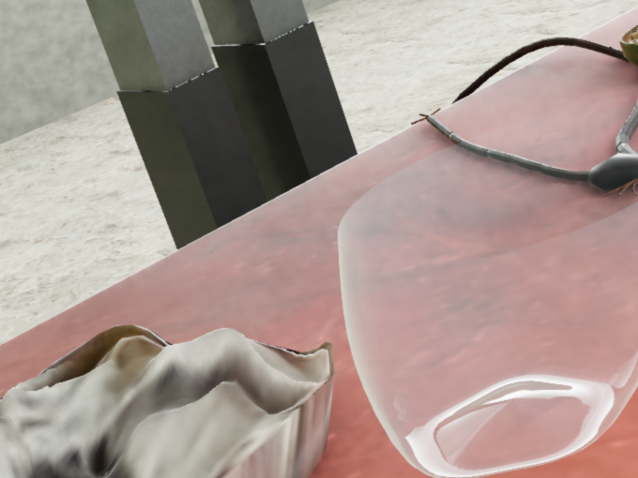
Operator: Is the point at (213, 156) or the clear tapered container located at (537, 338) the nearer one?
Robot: clear tapered container located at (537, 338)
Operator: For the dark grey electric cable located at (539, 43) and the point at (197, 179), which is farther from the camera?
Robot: point at (197, 179)
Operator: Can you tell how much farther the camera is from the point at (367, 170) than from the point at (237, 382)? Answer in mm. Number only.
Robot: 236
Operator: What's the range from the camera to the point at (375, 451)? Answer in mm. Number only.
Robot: 408
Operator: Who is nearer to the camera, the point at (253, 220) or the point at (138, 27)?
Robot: point at (253, 220)
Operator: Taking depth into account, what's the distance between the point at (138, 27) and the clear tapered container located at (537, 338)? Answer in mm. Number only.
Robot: 798
